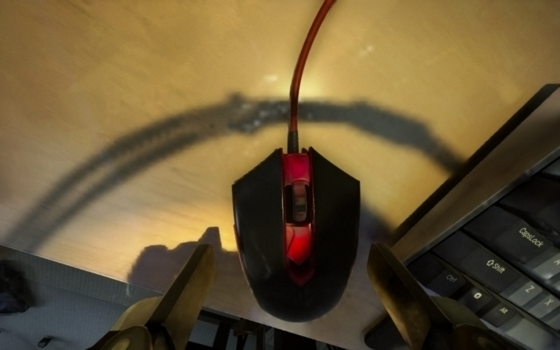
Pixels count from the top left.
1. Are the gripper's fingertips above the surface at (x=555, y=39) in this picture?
No
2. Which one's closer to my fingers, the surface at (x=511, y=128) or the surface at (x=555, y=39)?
The surface at (x=511, y=128)
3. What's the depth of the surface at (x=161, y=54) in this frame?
3.2 inches
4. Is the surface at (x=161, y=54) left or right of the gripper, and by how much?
2.5 inches to the left
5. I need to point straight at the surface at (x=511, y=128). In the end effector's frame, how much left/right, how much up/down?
4.9 inches to the right / 2.7 inches up
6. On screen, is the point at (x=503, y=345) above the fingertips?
No
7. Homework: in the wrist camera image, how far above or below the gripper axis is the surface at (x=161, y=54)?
4.1 inches up
